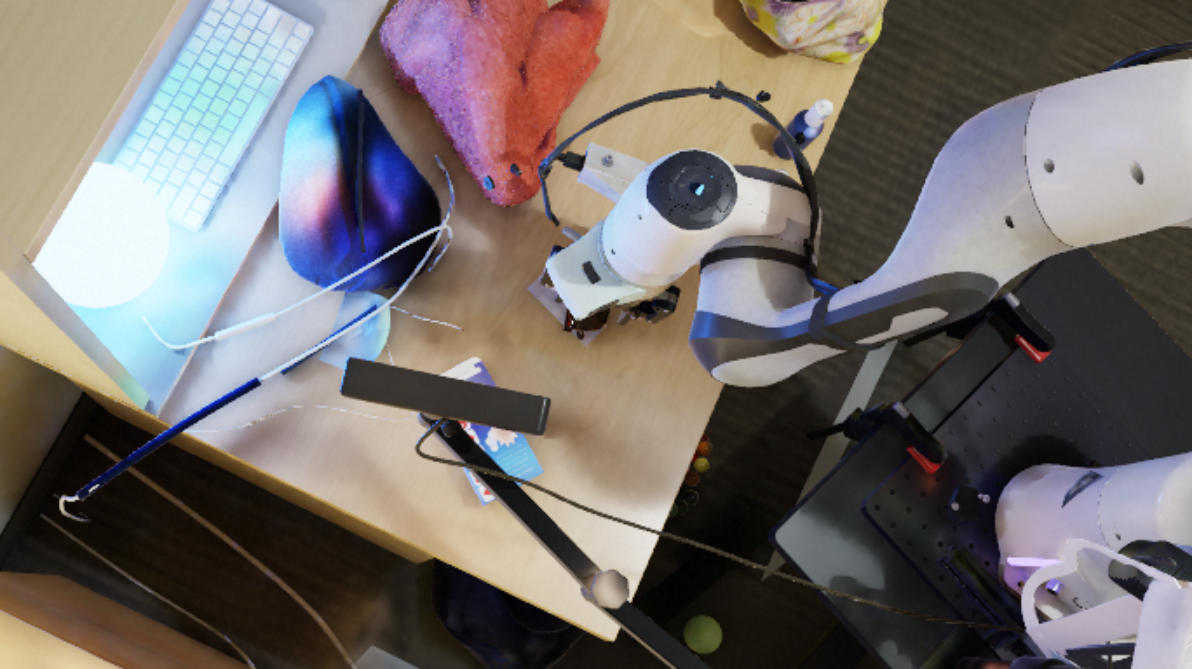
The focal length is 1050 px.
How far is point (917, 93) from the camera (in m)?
2.17
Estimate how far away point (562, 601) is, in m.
1.14
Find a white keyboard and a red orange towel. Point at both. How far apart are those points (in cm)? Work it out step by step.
White keyboard: pixel (201, 122), depth ≈ 116.4 cm
Red orange towel: pixel (433, 39), depth ≈ 112.1 cm
Offset across the image ≈ 26.9 cm
Depth offset = 116.4 - 112.1 = 4.3 cm
Straight-line distance = sqrt(offset across the image^2 + depth offset^2) = sqrt(26.9^2 + 4.3^2) = 27.2 cm
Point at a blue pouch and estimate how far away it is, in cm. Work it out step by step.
Position in the image: (354, 161)
Edges: (296, 108), (378, 257)
Size in the image = sqrt((378 - 296)^2 + (257 - 108)^2) = 170 px
Physical size ≈ 19.2 cm
Distance from the camera = focal length * physical size / size in the image = 1050 * 19.2 / 170 = 118.6 cm
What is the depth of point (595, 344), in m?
1.20
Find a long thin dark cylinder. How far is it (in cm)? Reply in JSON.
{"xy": [187, 424], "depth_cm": 110.0}
